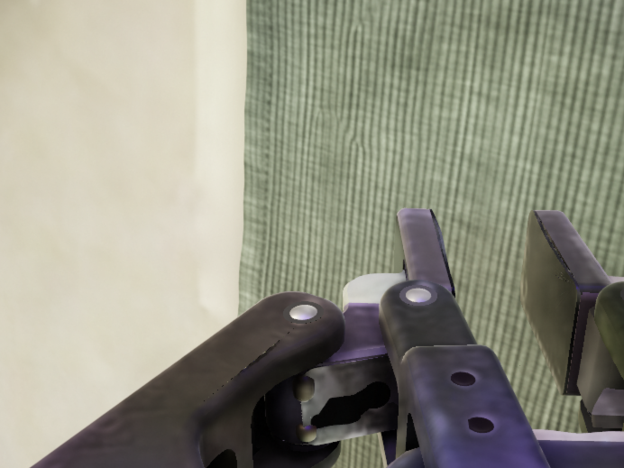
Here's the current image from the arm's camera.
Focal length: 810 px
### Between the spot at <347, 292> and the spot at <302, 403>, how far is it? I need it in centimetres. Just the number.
2.5

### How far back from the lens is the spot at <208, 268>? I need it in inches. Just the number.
13.1

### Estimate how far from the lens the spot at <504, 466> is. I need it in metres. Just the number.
0.084

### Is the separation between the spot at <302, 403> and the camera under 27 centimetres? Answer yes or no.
Yes

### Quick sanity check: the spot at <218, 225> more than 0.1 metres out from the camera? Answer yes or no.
Yes

